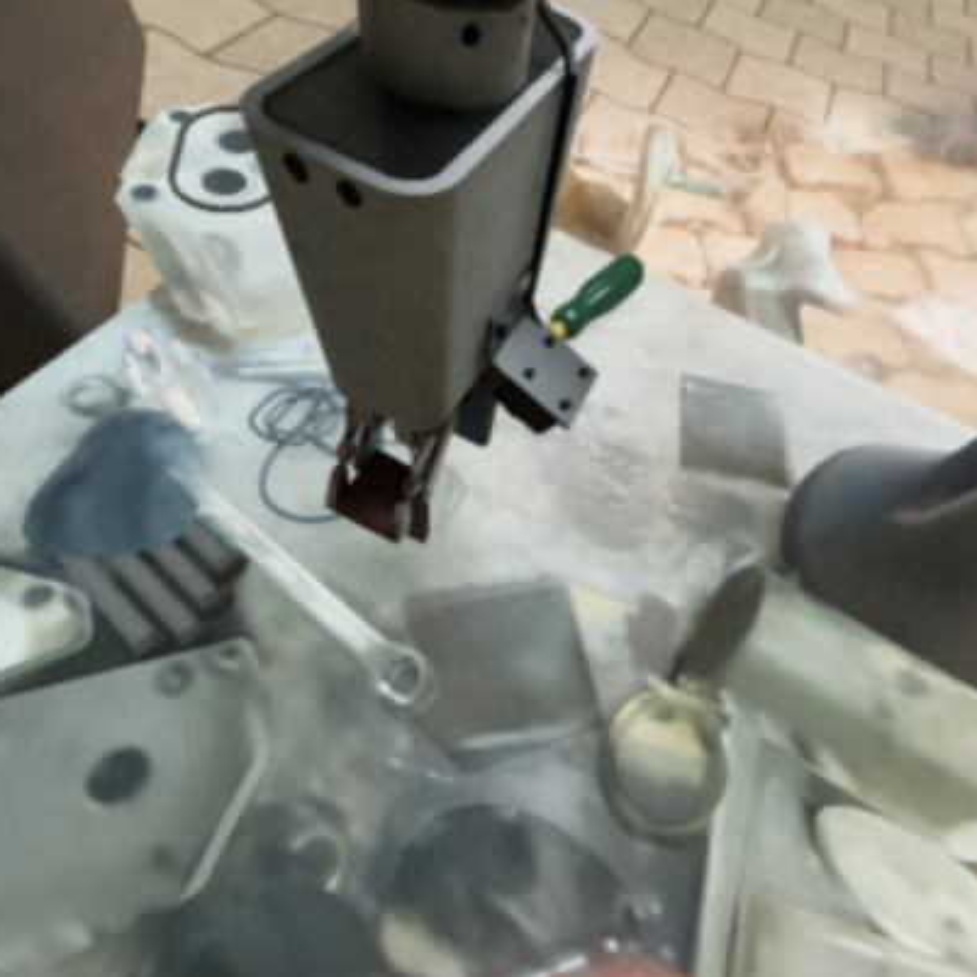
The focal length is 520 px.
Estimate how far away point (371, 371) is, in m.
0.140
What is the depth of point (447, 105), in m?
0.102
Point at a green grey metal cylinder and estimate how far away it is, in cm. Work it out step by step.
Pixel: (871, 707)
Edge pixels: (834, 784), (913, 653)
Span in the image = sqrt((913 - 834)^2 + (784 - 653)^2) = 153 px
Physical span: about 7.0 cm
Depth = focal length * physical span / span in the image = 520 * 7.0 / 153 = 23.8 cm
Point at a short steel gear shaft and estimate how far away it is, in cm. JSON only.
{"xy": [183, 395], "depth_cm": 29.3}
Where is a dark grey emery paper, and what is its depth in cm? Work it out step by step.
Pixel: (486, 644)
Edge pixels: (475, 599), (520, 755)
Span in the image = sqrt((520 - 475)^2 + (755 - 599)^2) = 162 px
Physical span: about 7.9 cm
Depth = focal length * physical span / span in the image = 520 * 7.9 / 162 = 25.4 cm
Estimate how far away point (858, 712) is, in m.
0.218
